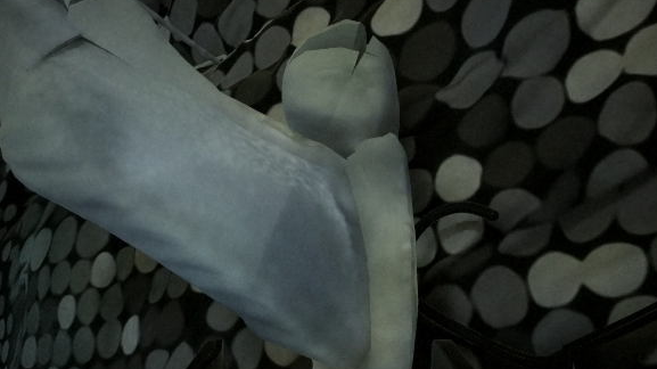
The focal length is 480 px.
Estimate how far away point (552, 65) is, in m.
0.260
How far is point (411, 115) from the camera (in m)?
0.304
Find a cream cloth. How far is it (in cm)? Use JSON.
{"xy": [105, 126], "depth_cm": 14.4}
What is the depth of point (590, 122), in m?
0.234
